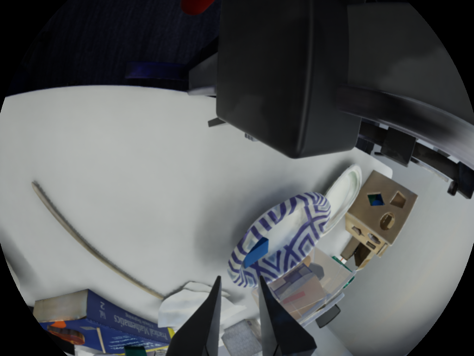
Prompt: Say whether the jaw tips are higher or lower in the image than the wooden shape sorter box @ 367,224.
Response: The jaw tips are lower in the image.

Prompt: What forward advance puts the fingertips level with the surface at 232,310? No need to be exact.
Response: About 11 centimetres, forward only.

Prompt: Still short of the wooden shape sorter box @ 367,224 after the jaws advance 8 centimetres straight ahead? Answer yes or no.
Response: Yes.

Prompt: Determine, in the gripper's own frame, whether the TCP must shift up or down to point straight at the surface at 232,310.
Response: Move the gripper down.

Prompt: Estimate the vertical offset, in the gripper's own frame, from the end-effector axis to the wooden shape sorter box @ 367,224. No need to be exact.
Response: It's 3 centimetres down in the gripper's frame.

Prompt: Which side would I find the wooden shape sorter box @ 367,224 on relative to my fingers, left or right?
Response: Right, as far as I can tell.

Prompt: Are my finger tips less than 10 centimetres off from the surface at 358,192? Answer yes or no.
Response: No.

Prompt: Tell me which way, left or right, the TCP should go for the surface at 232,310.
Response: From what I can see, left.

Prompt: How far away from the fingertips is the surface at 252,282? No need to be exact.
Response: 8 centimetres in a straight line.

